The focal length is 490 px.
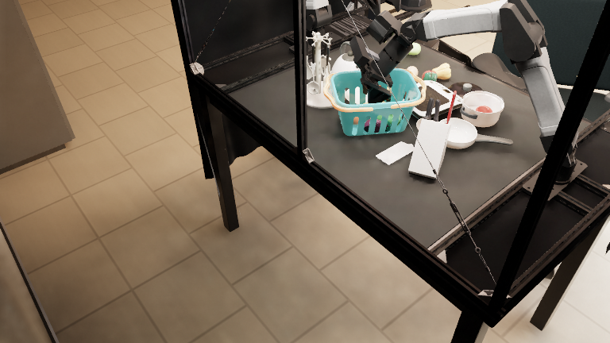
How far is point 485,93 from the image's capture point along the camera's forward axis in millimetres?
1441

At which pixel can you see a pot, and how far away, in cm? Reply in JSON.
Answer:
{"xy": [492, 99], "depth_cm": 143.6}

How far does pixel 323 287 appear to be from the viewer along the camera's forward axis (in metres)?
1.906

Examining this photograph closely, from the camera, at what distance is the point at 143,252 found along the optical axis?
205.5cm

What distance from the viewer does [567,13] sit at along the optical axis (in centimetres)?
179.9

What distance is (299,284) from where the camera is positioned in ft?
6.297

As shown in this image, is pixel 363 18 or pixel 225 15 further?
pixel 363 18

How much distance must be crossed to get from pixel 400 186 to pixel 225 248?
105.2 centimetres

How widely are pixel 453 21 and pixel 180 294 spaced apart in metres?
1.401

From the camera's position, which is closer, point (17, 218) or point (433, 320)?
point (433, 320)

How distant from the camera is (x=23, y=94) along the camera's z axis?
2.292 metres

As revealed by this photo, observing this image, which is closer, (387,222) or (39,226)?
(387,222)

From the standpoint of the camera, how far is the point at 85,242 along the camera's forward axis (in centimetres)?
209.9

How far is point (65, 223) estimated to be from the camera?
86.00 inches

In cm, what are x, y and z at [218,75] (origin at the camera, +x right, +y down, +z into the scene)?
(-29.3, -32.8, 165.4)

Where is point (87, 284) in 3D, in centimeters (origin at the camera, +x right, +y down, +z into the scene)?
(-86.4, 45.0, 193.6)

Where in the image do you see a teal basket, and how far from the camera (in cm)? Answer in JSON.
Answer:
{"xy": [347, 113], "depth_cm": 130.7}

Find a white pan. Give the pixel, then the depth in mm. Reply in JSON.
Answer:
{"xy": [465, 129], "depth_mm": 1384}

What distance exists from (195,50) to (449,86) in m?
0.846

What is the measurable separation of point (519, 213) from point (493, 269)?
7.60 inches
